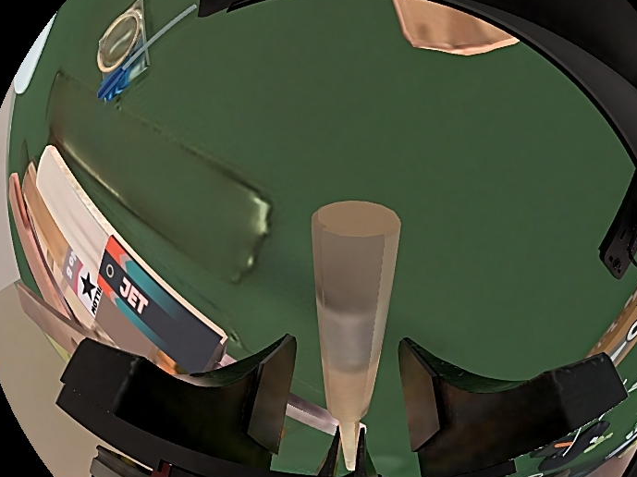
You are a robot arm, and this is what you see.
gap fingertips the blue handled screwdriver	41.0 cm
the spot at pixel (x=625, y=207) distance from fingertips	35.8 cm
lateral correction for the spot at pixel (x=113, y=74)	left
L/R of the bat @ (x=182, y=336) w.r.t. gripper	left
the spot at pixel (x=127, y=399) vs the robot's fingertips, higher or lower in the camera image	lower
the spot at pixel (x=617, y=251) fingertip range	34.4 cm
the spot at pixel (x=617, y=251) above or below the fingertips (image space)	above
